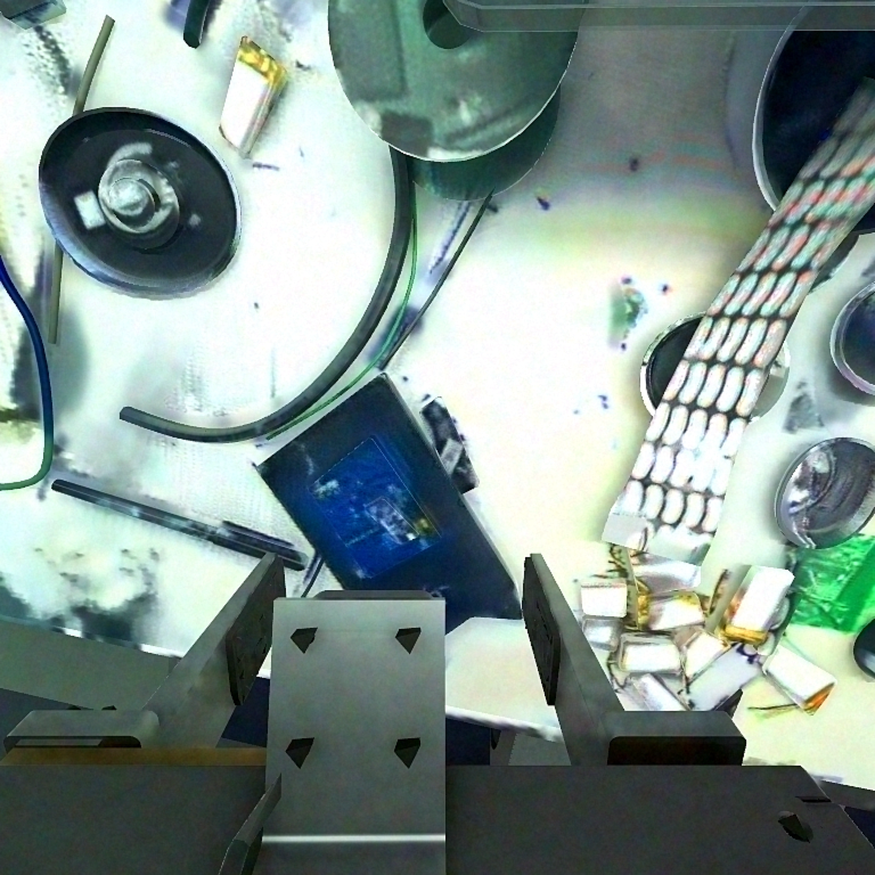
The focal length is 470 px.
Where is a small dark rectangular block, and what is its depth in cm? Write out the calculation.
Location: (435, 413)
Edges: (429, 403), (468, 490)
Size in pixels = √((468 - 429)² + (490 - 403)²) = 95 px
Physical size ≈ 5.0 cm
Distance = focal length × physical size / size in pixels = 470 × 5.0 / 95 = 24.7 cm
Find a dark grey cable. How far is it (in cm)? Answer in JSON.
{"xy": [360, 332], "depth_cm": 22.6}
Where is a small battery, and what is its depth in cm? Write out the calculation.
Location: (801, 677)
Edges: (770, 656), (825, 699)
Size in pixels = √((825 - 770)² + (699 - 656)²) = 70 px
Physical size ≈ 3.9 cm
Distance = focal length × physical size / size in pixels = 470 × 3.9 / 70 = 26.2 cm
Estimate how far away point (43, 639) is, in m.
0.52
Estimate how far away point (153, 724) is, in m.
0.10
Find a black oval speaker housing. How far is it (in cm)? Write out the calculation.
Location: (138, 236)
Edges: (41, 201), (238, 201)
Size in pixels = 238 - 41 = 197 px
Physical size ≈ 9.5 cm
Distance = focal length × physical size / size in pixels = 470 × 9.5 / 197 = 22.7 cm
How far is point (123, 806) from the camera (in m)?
0.08
